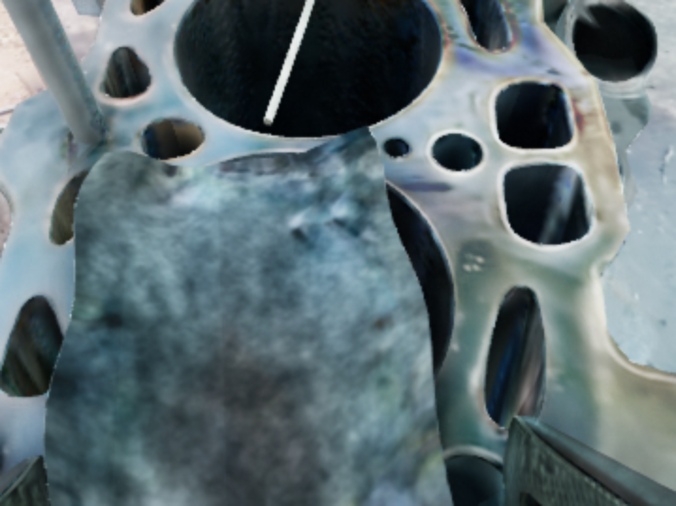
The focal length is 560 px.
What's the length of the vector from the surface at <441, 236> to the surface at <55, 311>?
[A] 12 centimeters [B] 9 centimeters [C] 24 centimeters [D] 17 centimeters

B

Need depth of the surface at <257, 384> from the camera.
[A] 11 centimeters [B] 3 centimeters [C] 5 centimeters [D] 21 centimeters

A

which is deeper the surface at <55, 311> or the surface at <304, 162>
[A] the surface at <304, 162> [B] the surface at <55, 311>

A

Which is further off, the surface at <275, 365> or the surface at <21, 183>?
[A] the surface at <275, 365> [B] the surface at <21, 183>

B

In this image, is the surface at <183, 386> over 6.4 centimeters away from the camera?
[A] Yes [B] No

A

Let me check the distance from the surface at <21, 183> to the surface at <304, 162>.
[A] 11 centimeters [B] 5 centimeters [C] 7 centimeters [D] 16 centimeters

C

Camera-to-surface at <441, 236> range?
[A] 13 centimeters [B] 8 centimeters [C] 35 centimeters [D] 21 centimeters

A

